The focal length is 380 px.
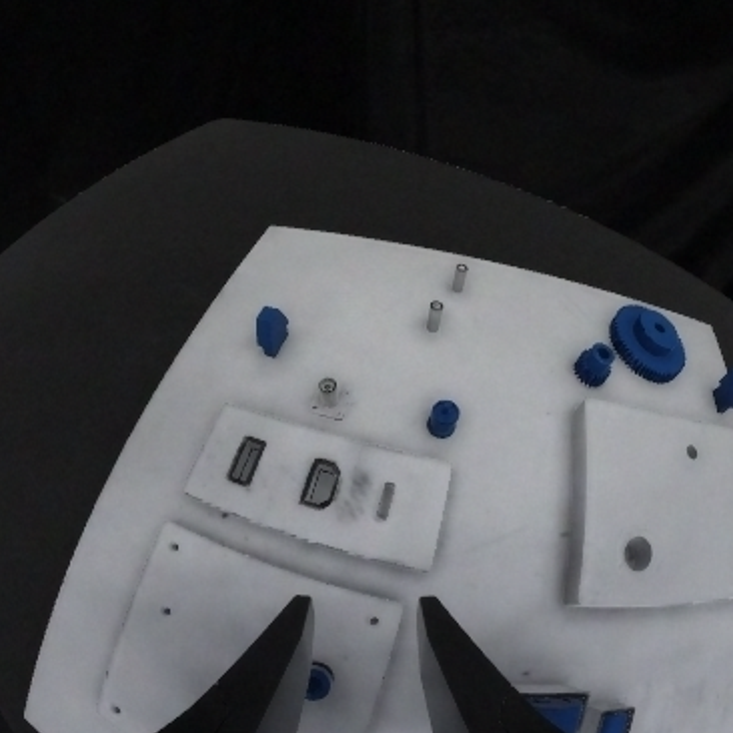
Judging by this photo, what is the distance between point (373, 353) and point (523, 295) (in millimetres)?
114

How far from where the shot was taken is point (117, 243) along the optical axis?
0.974 feet

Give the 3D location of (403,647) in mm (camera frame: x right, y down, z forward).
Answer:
(15, 115, 125)

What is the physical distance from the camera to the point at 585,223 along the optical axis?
309 millimetres

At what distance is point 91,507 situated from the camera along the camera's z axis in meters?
0.160

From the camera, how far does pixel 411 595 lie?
13.8 centimetres

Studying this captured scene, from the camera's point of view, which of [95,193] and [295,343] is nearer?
[295,343]

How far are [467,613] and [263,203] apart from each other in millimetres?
346

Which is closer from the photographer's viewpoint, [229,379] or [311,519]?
[311,519]

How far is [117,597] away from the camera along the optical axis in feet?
0.423

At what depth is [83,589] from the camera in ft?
0.419

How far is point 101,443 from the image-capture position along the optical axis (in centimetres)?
18.2

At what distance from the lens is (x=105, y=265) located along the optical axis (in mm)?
278

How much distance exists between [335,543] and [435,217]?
265 millimetres

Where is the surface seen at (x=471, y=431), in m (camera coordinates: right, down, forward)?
(0.052, 0.033, 0.182)

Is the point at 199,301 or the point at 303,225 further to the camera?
the point at 303,225

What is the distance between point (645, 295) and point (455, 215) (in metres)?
0.181
